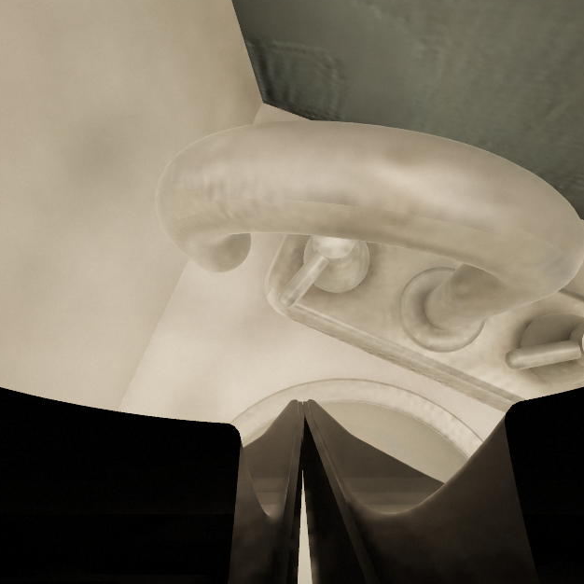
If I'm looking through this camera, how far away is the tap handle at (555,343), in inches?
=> 6.8
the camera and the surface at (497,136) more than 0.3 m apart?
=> no
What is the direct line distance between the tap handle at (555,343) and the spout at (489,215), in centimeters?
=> 11.5
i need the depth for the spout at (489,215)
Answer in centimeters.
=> 7.9
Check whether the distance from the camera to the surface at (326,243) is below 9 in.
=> yes
